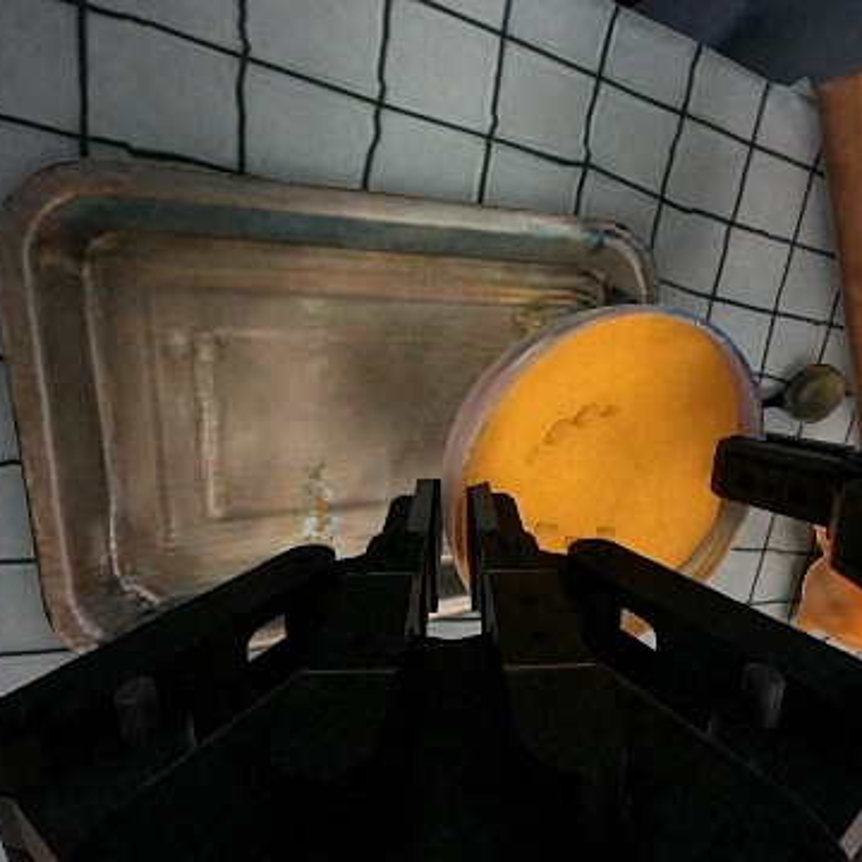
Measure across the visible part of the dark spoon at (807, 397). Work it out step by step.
Actual span ≈ 3.9 cm
Edge pixels: (786, 413), (842, 373)
Span in the image = √((842 − 786)² + (413 − 373)²) = 69 px
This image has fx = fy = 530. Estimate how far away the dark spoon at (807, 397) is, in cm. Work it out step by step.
Distance from the camera = focal length × actual span / span in the image = 530 × 3.9 / 69 = 30.0 cm
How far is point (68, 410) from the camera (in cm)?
18.0
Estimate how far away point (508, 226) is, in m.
0.21
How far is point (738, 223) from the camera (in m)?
0.28
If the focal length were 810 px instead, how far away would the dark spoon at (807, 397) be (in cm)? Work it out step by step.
Distance from the camera = focal length × actual span / span in the image = 810 × 3.9 / 69 = 45.8 cm
